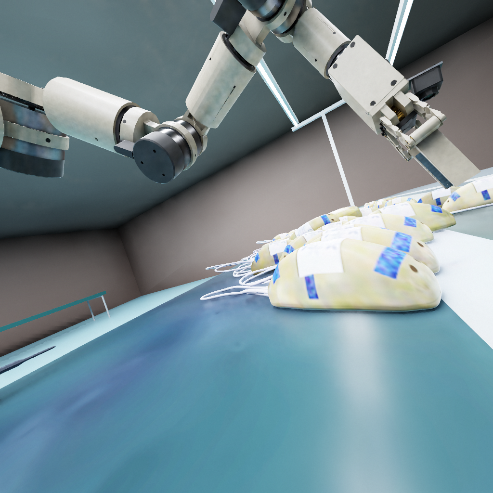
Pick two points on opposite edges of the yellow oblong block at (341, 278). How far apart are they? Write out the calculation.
Actual size ≈ 3.7 cm
Edges: (341, 310), (342, 238)
Size in pixels = √((342 - 341)² + (310 - 238)²) = 72 px
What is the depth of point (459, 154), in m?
0.21
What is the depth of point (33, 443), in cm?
8.6
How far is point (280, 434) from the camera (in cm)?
5.5
